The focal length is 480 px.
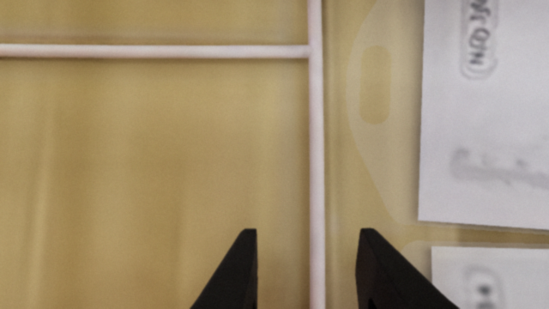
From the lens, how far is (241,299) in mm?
73

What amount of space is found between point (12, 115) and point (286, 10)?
8.9 centimetres

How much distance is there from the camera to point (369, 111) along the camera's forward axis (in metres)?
0.145

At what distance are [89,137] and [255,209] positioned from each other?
0.177 ft

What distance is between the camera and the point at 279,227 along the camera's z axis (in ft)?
0.460

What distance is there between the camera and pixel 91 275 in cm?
13.9

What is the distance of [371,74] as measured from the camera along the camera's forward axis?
0.147 metres

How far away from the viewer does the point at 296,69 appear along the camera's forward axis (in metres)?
0.147

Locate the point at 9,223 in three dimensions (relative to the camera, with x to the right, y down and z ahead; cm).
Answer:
(-7.7, 2.0, 14.1)

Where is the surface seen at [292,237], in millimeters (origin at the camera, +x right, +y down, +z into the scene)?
(5, 24, 140)

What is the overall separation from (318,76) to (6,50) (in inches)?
3.68

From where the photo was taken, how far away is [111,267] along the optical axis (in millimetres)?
139

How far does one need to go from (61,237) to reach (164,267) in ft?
0.103

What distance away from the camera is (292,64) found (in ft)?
0.484

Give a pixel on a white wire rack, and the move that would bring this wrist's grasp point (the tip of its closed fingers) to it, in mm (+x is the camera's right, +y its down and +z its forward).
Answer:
(29, 50), offset (-80, -52, 35)
